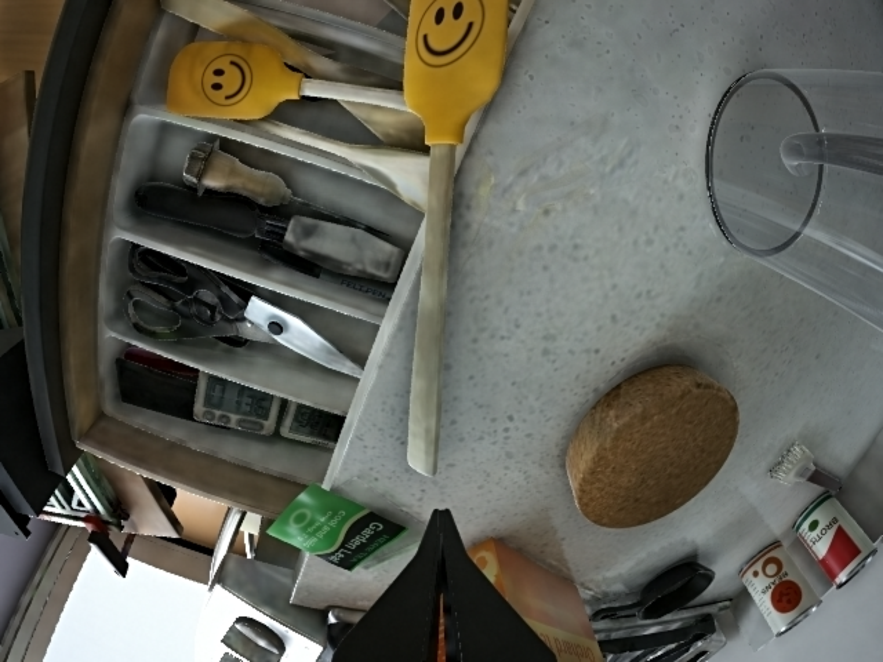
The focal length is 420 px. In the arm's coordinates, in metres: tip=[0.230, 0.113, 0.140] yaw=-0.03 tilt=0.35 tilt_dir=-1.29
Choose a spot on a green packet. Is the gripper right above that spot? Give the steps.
Green packet: at (323, 522)
Going straight down, the gripper lands at: (430, 435)
Offset right in the picture ≈ -0.065 m
Offset up in the picture ≈ -0.088 m
Picture right, in the arm's axes = (cos(yaw), sin(yaw)) = (cos(-0.03), sin(-0.03)) = (1.000, -0.030)
Picture up, in the arm's axes = (-sin(yaw), cos(yaw)) = (0.030, 1.000)
Move = offset right * picture right + offset up * picture up = -0.065 * (1.000, -0.030) + (-0.088) * (0.030, 1.000) = (-0.068, -0.086) m
New position = tip + move = (0.230, 0.113) + (-0.068, -0.086) = (0.162, 0.027) m
Length of the move = sqrt((-0.068)^2 + (-0.086)^2) = 0.110 m
Lined up (within 0.02 m)? 0.110 >= 0.02, so no
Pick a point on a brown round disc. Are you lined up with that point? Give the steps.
Brown round disc: at (675, 442)
Going straight down, the gripper lands at: (430, 435)
Offset right in the picture ≈ 0.137 m
Offset up in the picture ≈ -0.022 m
Picture right, in the arm's axes = (cos(yaw), sin(yaw)) = (cos(-0.03), sin(-0.03)) = (1.000, -0.030)
Picture up, in the arm's axes = (-sin(yaw), cos(yaw)) = (0.030, 1.000)
Move = offset right * picture right + offset up * picture up = 0.137 * (1.000, -0.030) + (-0.022) * (0.030, 1.000) = (0.136, -0.026) m
New position = tip + move = (0.230, 0.113) + (0.136, -0.026) = (0.366, 0.087) m
Length of the move = sqrt(0.136^2 + (-0.026)^2) = 0.138 m
Lined up (within 0.02 m)? 0.138 >= 0.02, so no
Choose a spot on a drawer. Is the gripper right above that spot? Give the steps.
Drawer: at (112, 37)
Going straight down, the gripper lands at: (430, 435)
Offset right in the picture ≈ -0.191 m
Offset up in the picture ≈ 0.216 m
Picture right, in the arm's axes = (cos(yaw), sin(yaw)) = (cos(-0.03), sin(-0.03)) = (1.000, -0.030)
Picture up, in the arm's axes = (-sin(yaw), cos(yaw)) = (0.030, 1.000)
Move = offset right * picture right + offset up * picture up = -0.191 * (1.000, -0.030) + 0.216 * (0.030, 1.000) = (-0.185, 0.222) m
New position = tip + move = (0.230, 0.113) + (-0.185, 0.222) = (0.045, 0.335) m
Length of the move = sqrt((-0.185)^2 + 0.222^2) = 0.289 m
Lined up (within 0.02 m)? 0.289 >= 0.02, so no
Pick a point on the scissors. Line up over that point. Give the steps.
Scissors: at (197, 322)
Going straight down, the gripper lands at: (430, 435)
Offset right in the picture ≈ -0.179 m
Offset up in the picture ≈ -0.006 m (measured parallel to the ground, though from here the point appears above the landing spot)
Picture right, in the arm's axes = (cos(yaw), sin(yaw)) = (cos(-0.03), sin(-0.03)) = (1.000, -0.030)
Picture up, in the arm's axes = (-sin(yaw), cos(yaw)) = (0.030, 1.000)
Move = offset right * picture right + offset up * picture up = -0.179 * (1.000, -0.030) + (-0.006) * (0.030, 1.000) = (-0.179, -0.001) m
New position = tip + move = (0.230, 0.113) + (-0.179, -0.001) = (0.051, 0.112) m
Length of the move = sqrt((-0.179)^2 + (-0.001)^2) = 0.179 m
Lined up before moving (within 0.02 m)? 0.179 >= 0.02, so no
